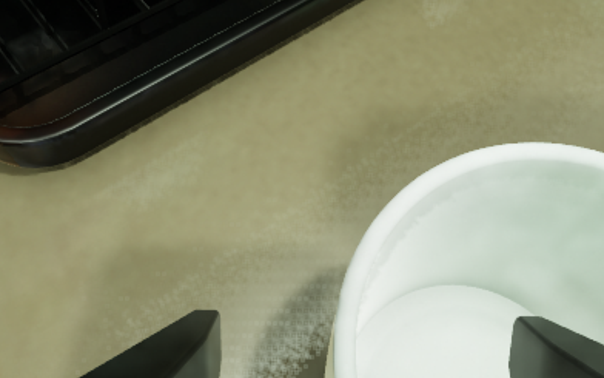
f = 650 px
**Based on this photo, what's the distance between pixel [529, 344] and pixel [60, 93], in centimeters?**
16.1 centimeters

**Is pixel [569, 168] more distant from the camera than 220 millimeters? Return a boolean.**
false

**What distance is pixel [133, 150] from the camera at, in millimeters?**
204 millimeters

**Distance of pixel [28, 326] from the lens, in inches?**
7.0 inches

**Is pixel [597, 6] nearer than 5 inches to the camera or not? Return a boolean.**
false

